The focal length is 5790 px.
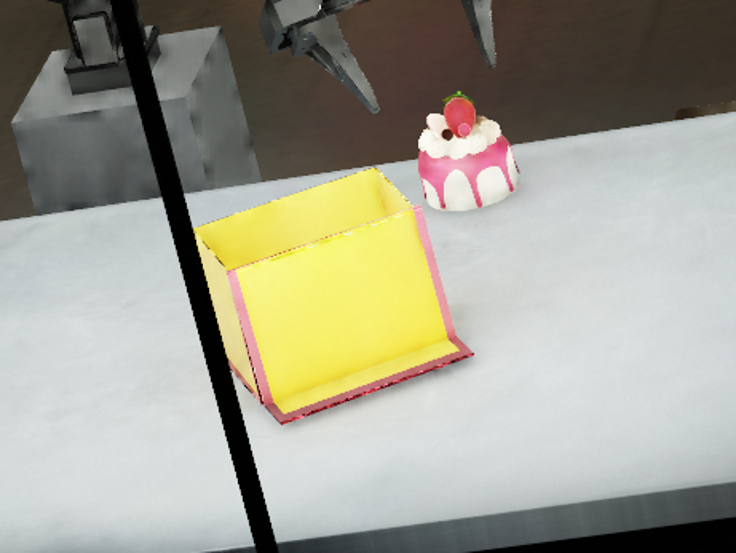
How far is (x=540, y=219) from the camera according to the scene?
13.170ft

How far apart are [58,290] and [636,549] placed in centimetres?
62.2

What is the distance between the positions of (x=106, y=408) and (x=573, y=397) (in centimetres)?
34.7

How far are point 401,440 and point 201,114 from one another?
755 millimetres

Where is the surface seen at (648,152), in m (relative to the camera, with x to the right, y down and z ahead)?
(0.198, -0.087, 4.080)

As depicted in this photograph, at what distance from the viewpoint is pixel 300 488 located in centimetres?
370.2

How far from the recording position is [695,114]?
183.59 inches

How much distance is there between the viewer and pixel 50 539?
146.45 inches

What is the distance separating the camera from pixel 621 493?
3587 millimetres

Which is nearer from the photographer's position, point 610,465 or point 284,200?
point 610,465

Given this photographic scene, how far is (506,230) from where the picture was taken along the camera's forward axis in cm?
401.0

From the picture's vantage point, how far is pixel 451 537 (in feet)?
11.860

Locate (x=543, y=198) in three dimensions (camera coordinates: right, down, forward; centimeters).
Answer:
(12.3, -5.4, 404.7)

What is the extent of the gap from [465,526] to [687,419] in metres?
0.164

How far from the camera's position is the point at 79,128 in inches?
174.27

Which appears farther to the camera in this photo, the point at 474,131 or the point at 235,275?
the point at 474,131
